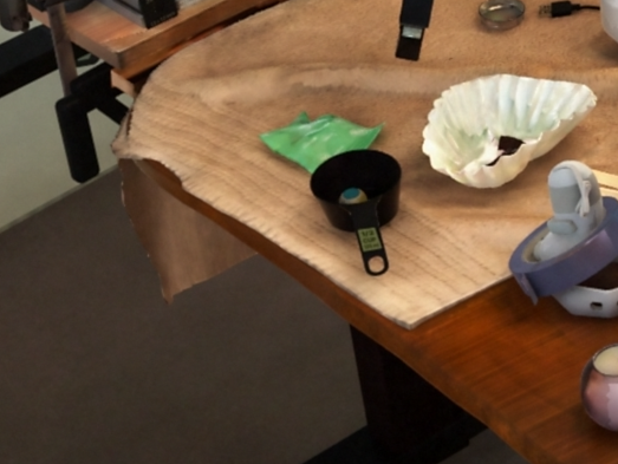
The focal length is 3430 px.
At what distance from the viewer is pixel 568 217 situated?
2.853 m

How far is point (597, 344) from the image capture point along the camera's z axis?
282.6 centimetres

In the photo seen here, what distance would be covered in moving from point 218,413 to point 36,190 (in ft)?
2.038

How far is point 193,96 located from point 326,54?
0.138m

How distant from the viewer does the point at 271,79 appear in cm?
323.3

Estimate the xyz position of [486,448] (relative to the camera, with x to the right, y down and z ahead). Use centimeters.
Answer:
(20.7, 25.3, 402.7)

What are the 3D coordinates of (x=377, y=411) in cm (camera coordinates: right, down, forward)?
(7.7, 20.3, 388.3)

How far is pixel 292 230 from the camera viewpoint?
3.033 metres

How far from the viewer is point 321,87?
322.5 cm

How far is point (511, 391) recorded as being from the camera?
9.146 feet

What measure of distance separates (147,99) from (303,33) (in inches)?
6.81

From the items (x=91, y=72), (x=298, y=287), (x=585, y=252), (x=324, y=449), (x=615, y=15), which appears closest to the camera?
(x=585, y=252)

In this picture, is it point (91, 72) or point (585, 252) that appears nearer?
point (585, 252)

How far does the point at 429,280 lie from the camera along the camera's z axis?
2.933 m

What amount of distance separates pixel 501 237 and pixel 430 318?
0.117 m

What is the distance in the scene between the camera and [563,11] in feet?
10.750

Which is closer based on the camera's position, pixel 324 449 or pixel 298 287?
pixel 324 449
